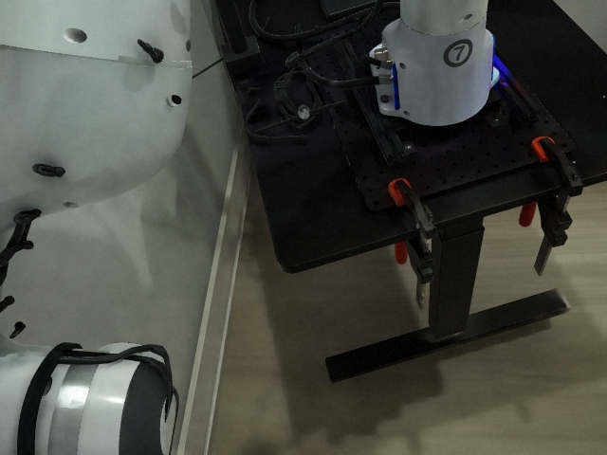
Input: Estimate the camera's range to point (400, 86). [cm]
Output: 73.6 centimetres
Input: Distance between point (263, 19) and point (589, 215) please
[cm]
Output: 109.4 centimetres
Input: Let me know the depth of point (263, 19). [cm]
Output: 107.1 centimetres
